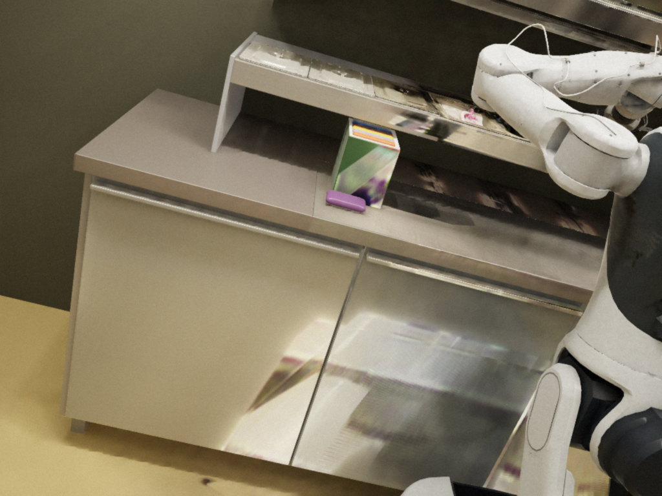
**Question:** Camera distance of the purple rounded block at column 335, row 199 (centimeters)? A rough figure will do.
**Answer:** 145 centimetres.

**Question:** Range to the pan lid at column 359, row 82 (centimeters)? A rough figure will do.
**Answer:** 157 centimetres.

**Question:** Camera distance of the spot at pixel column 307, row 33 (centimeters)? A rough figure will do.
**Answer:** 184 centimetres.

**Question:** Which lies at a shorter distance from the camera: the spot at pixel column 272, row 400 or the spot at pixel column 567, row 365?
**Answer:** The spot at pixel column 567, row 365.

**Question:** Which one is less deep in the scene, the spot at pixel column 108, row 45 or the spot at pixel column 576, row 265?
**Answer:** The spot at pixel column 576, row 265.

